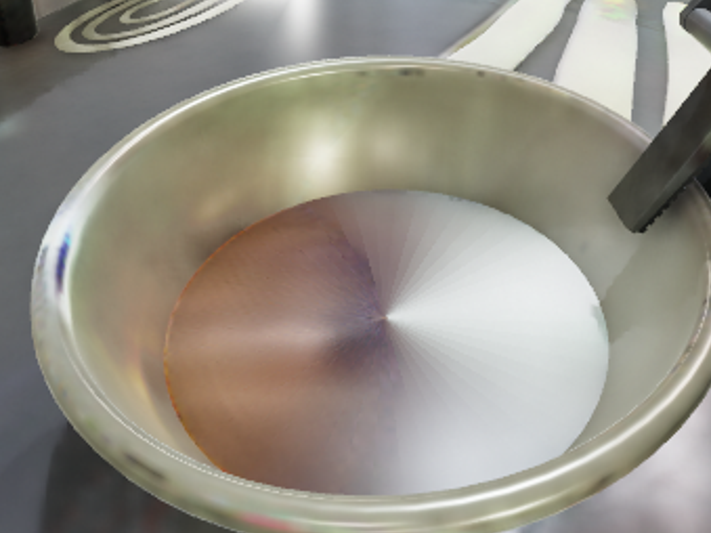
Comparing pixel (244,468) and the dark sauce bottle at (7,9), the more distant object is the dark sauce bottle at (7,9).
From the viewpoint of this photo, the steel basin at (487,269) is 26.5 centimeters away.
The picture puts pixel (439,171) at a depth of 30.6 centimeters.
